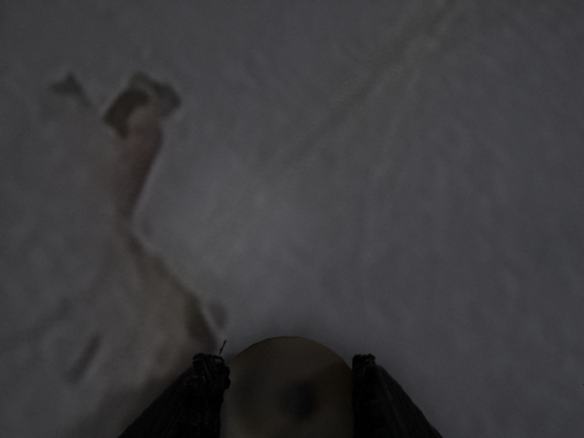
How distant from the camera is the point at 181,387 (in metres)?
0.082

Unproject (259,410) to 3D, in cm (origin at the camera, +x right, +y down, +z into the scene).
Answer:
(-0.5, 2.9, 9.4)

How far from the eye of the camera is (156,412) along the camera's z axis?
0.243 feet

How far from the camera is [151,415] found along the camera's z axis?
7.3cm

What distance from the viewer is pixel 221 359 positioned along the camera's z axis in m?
0.094

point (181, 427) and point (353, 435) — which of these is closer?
point (181, 427)

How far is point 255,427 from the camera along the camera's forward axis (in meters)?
0.093

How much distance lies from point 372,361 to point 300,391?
0.015 m

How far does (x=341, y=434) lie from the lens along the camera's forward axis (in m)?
0.092

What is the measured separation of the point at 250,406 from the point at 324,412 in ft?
0.037

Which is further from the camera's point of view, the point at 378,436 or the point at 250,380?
the point at 250,380

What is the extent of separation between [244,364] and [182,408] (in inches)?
0.93

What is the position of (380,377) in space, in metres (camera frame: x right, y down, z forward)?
(0.013, 0.023, 0.088)

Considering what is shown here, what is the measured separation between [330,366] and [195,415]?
30mm

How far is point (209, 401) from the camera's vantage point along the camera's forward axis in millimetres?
84

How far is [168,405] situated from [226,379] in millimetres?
19

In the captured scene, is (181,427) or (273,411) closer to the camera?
(181,427)

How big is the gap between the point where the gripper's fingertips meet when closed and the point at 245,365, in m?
0.008

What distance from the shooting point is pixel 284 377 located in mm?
98

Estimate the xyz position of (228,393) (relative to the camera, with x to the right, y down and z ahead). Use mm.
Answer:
(-10, 27, 96)

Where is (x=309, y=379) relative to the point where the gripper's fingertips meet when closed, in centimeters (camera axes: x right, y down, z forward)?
(0.3, -0.2, -0.1)

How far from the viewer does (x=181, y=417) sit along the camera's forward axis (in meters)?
0.073
